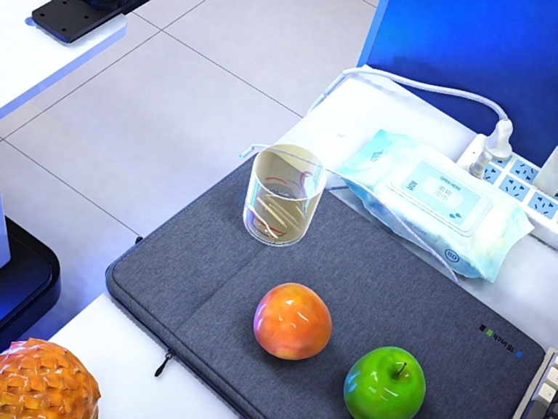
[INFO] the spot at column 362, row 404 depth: 696 mm
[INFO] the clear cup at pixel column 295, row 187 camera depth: 873 mm
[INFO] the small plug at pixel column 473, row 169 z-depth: 953 mm
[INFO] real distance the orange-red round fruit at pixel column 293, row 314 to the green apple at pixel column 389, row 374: 103 mm
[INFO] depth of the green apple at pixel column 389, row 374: 704 mm
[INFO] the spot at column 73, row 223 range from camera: 1731 mm
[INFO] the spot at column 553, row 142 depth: 995 mm
